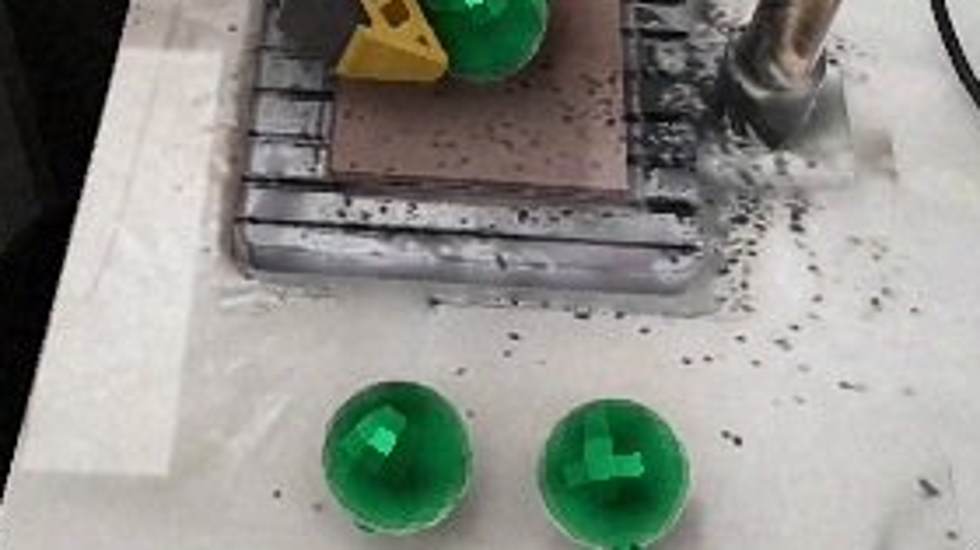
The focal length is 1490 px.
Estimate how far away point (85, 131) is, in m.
1.201
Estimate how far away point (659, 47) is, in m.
0.614
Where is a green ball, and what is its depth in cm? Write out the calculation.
Pixel: (376, 439)
Opposite edges: (397, 381), (397, 532)
Size in the image = 532 - 381 = 151 px
Physical size ≈ 4.9 cm
Distance from the camera = focal length · physical size / size in the image = 1490 · 4.9 / 151 = 48.4 cm
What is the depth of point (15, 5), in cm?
108.1
